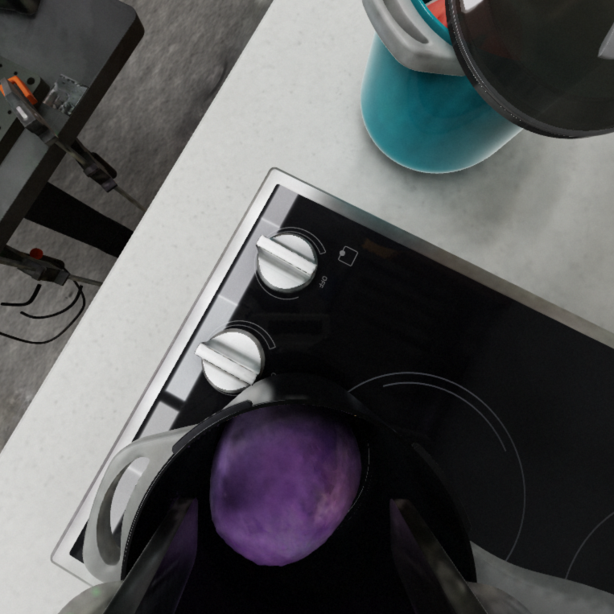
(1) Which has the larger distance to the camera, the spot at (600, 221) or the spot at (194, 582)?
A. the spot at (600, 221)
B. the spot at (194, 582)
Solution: A
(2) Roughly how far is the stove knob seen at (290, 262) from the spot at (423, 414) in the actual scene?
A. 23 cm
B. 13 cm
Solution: B
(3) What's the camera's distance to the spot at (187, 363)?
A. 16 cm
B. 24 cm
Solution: A
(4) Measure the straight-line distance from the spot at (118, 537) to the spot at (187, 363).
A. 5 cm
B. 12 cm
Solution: B
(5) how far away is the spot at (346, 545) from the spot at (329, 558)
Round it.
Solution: 1 cm.
